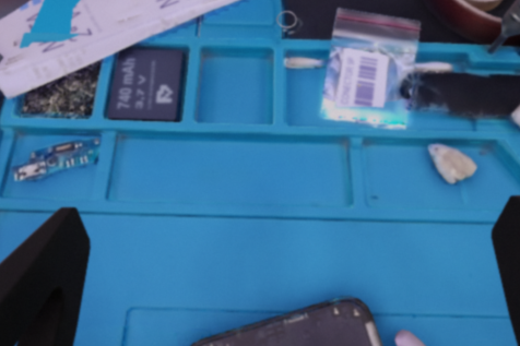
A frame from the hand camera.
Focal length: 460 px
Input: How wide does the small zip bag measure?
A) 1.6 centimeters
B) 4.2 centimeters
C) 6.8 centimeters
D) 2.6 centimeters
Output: B)
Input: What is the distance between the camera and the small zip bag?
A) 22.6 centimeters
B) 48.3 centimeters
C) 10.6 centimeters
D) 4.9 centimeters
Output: A)
